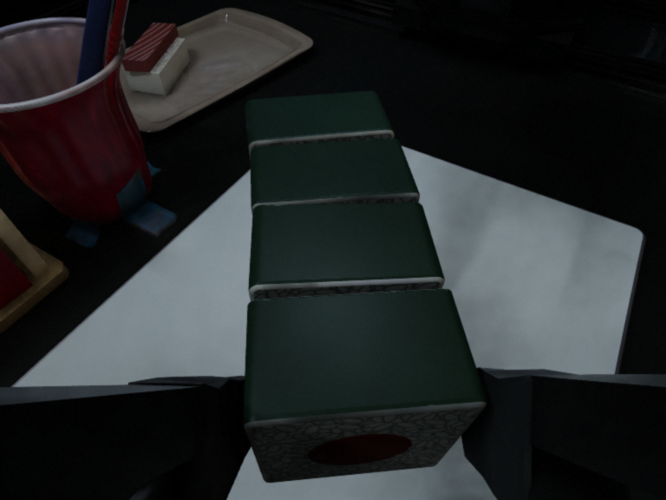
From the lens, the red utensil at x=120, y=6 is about 0.231 m away.
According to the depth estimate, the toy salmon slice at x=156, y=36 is 0.425 m from the camera.
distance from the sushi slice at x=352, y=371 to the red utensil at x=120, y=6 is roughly 0.247 m
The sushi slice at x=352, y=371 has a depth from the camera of 0.068 m.
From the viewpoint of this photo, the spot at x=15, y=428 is 0.029 m away.
